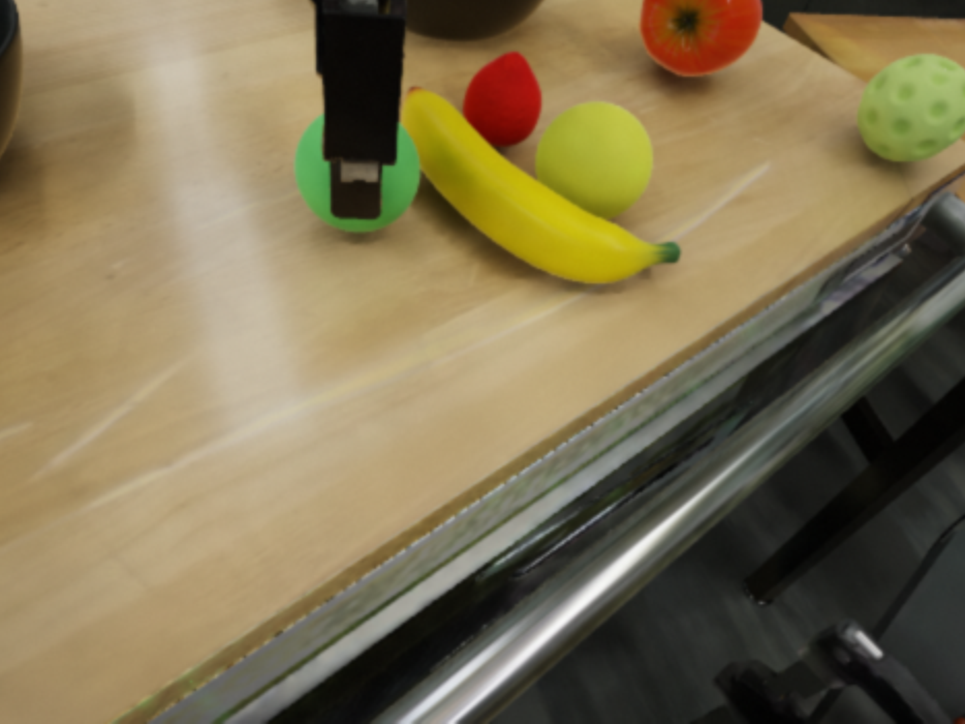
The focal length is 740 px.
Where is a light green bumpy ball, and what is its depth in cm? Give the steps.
Pixel: (924, 127)
Opposite edges: (916, 56), (916, 160)
Apparent span = 160 − 56 = 104 px
True span ≈ 6.3 cm
Distance from the camera = focal length × true span / apparent span = 740 × 6.3 / 104 = 44.8 cm
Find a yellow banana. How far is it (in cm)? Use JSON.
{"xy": [445, 133], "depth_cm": 38.3}
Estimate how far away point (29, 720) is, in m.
0.221
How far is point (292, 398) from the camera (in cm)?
30.7
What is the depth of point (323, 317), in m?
0.337
